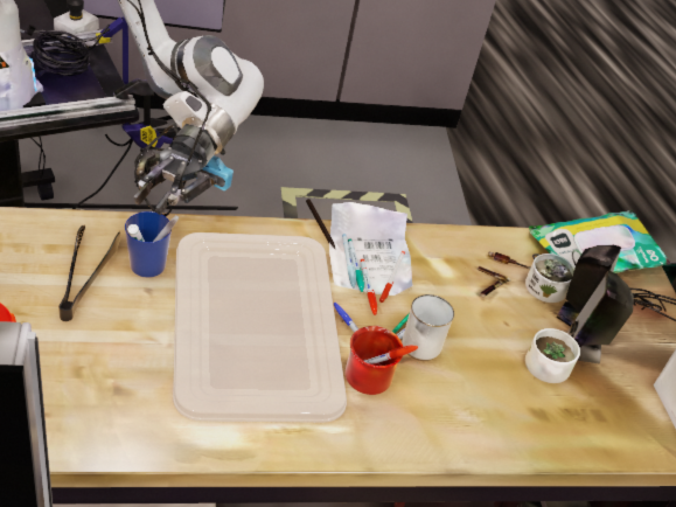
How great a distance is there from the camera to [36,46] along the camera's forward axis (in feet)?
6.897

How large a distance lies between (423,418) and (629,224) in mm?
698

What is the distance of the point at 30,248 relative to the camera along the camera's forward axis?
164.2 cm

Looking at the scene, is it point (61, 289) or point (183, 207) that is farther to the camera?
point (183, 207)

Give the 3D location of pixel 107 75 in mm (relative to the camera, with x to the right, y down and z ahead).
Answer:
(-546, -423, 2170)

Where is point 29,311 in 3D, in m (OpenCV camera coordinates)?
(-0.522, 0.098, 1.533)

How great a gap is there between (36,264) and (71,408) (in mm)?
330

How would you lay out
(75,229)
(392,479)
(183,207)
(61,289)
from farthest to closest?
(183,207) → (75,229) → (61,289) → (392,479)

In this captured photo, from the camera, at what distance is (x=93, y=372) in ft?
4.790

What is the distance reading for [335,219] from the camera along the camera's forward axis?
70.63 inches

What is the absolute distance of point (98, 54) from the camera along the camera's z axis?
222.7cm

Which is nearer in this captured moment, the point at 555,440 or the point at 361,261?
the point at 555,440

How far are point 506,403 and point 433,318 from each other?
0.189 m

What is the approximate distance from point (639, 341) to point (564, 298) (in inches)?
6.07

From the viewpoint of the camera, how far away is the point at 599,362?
164.7 centimetres

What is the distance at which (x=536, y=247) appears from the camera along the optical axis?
186.4 centimetres

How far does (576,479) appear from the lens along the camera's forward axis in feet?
4.841
